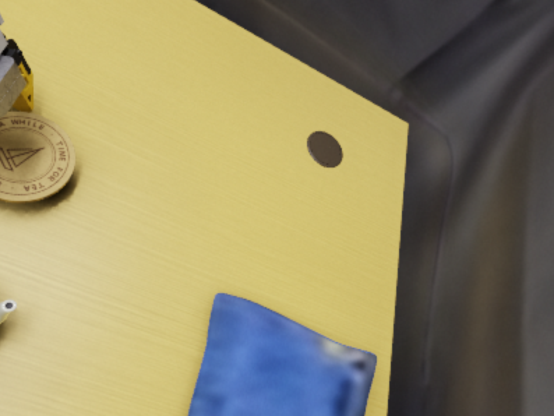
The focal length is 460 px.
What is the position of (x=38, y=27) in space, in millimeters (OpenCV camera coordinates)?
(-279, -211, 526)

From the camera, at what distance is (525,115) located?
62.3 centimetres

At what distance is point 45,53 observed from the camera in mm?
517

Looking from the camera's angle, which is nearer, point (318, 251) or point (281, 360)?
point (281, 360)

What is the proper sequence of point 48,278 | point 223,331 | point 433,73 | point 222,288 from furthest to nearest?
point 433,73 → point 222,288 → point 223,331 → point 48,278

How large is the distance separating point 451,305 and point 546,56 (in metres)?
0.370

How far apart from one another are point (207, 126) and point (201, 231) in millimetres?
143

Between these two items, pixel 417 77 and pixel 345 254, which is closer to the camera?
pixel 345 254

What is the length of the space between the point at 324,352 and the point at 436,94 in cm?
56.5

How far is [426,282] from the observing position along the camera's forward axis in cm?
71.3

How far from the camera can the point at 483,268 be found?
0.569m

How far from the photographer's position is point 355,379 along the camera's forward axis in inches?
20.05

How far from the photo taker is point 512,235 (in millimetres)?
517

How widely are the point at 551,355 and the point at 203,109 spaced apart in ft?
1.488

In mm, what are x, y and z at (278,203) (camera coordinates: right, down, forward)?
(1, -6, 586)

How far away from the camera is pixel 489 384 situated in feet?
1.513

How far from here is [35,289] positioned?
42.1 cm
